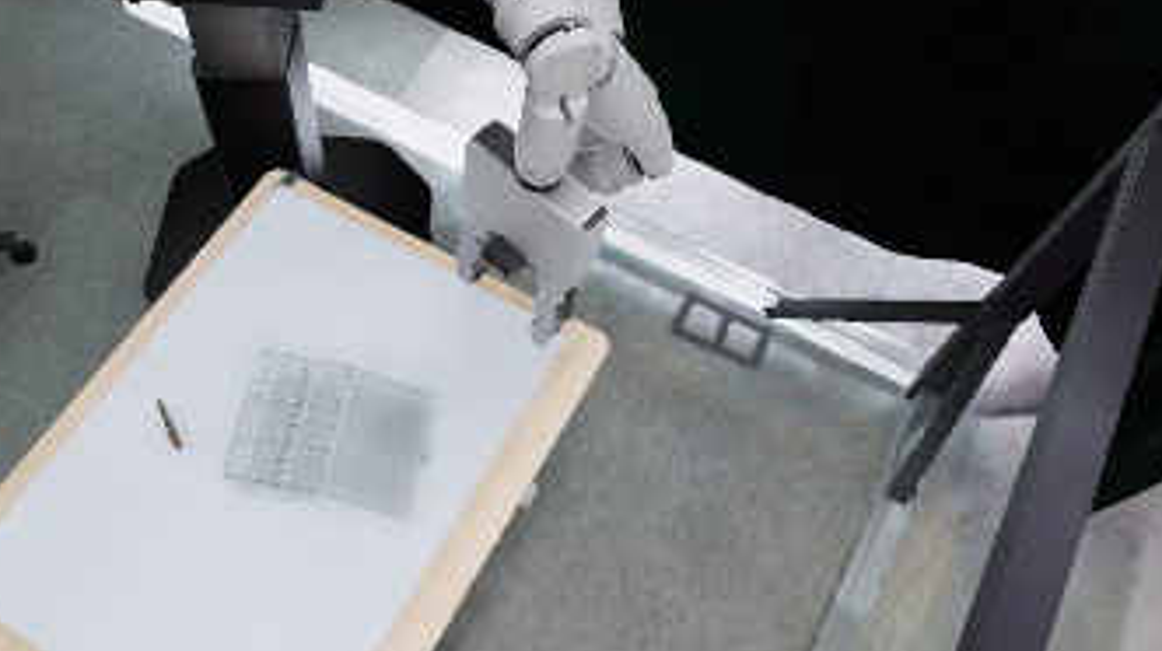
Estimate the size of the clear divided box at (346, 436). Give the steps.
True size ≈ 25.4 cm
Endpoints: (241, 415), (430, 453)
Size in pixels = √((430 - 241)² + (453 - 415)²) = 193 px
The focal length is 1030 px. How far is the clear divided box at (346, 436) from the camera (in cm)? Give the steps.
Depth = focal length × true size / size in pixels = 1030 × 25.4 / 193 = 135.6 cm
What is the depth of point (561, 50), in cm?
79.9
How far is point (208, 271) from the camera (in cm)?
148.8
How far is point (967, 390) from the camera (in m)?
1.806
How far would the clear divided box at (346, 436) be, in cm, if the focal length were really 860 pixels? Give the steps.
Depth = focal length × true size / size in pixels = 860 × 25.4 / 193 = 113.2 cm
